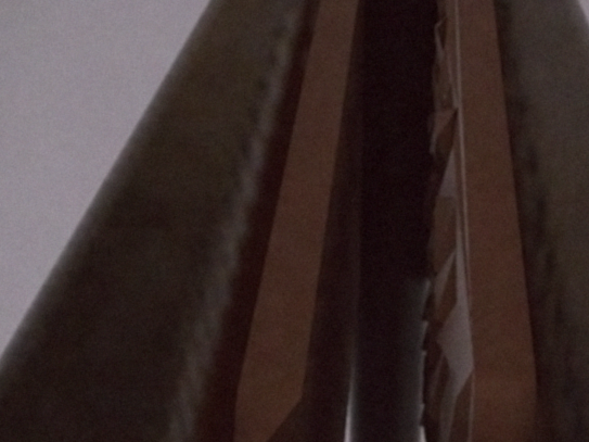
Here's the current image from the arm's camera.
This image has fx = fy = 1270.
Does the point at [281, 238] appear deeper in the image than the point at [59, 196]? no
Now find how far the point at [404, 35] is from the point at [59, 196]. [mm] 182 mm
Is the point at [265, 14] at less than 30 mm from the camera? no
